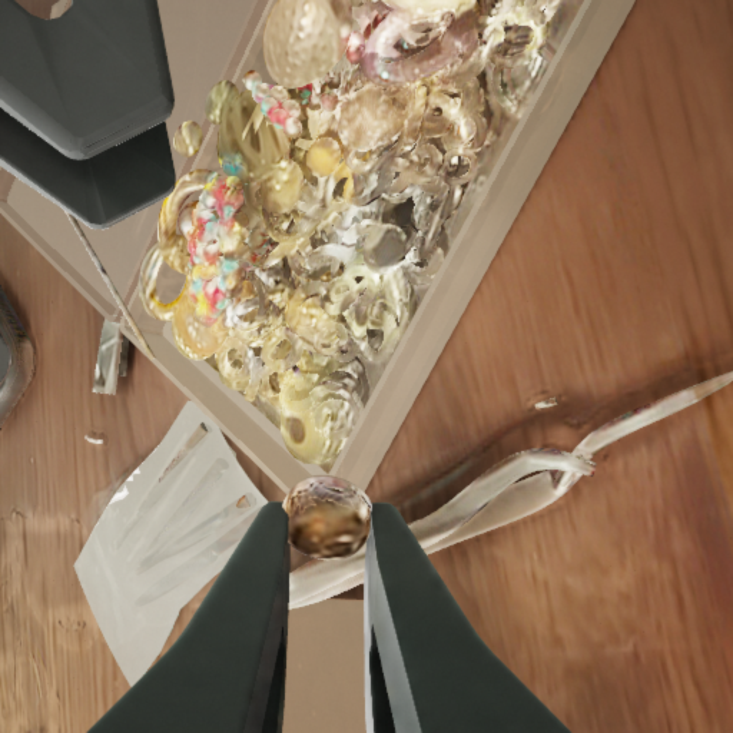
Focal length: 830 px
Query: In a straight line, how far is the multicoloured bead bracelet from the fingertips? Tell me briefly.
Result: About 0.104 metres straight-line.
